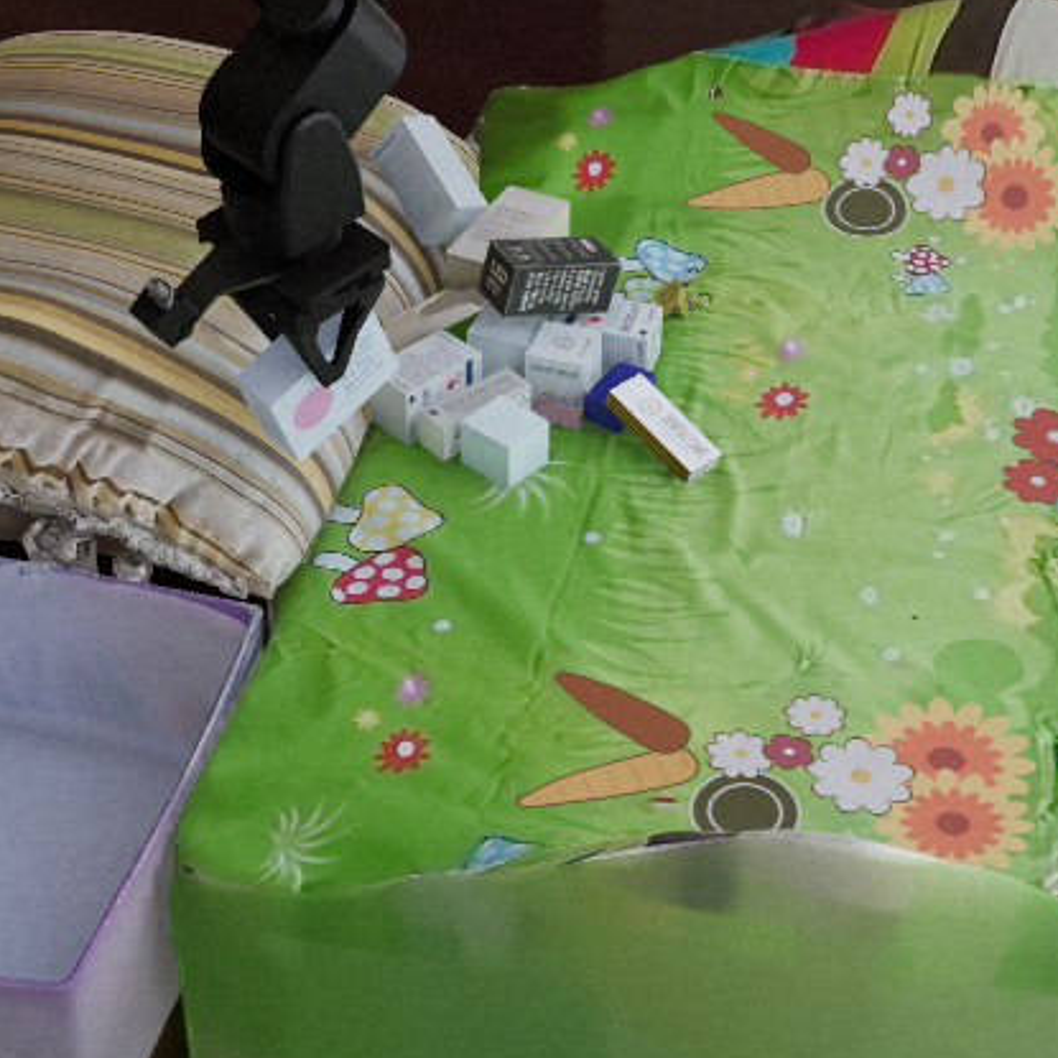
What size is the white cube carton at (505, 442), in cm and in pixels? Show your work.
Actual size ≈ 6.1 cm
Edge pixels: (464, 420), (545, 463)
Size in the image = √((545 − 464)² + (463 − 420)²) = 92 px
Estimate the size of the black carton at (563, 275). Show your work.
Actual size ≈ 9.4 cm
Edge pixels: (479, 280), (619, 273)
Size in the image = √((619 − 479)² + (280 − 273)²) = 140 px
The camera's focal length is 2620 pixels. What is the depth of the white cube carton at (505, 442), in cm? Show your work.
Depth = focal length × actual size ÷ size in the image = 2620 × 6.1 ÷ 92 = 173.7 cm
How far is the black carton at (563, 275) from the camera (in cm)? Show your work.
Depth = focal length × actual size ÷ size in the image = 2620 × 9.4 ÷ 140 = 175.9 cm
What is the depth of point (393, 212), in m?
1.815
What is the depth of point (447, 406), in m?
1.684
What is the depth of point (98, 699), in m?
1.636
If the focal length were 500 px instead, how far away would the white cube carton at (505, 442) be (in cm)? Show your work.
Depth = focal length × actual size ÷ size in the image = 500 × 6.1 ÷ 92 = 33.2 cm
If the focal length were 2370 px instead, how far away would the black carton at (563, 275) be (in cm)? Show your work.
Depth = focal length × actual size ÷ size in the image = 2370 × 9.4 ÷ 140 = 159.1 cm
